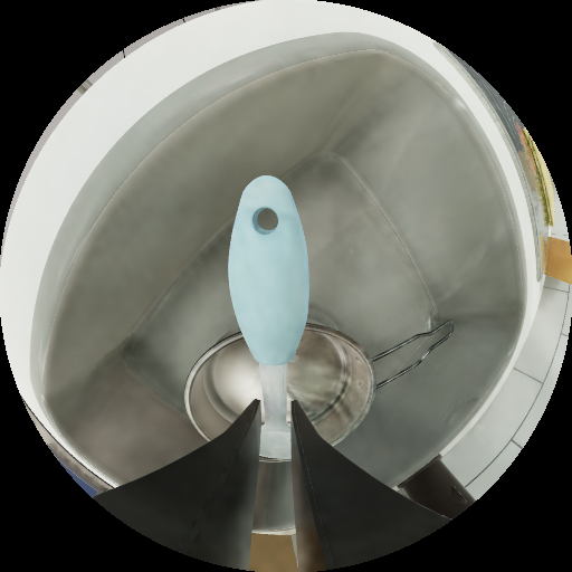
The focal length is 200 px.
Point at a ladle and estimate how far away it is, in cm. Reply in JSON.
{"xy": [267, 275], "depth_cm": 4.2}
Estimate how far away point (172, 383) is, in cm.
10.1
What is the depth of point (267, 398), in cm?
6.5
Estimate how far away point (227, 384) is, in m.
0.105
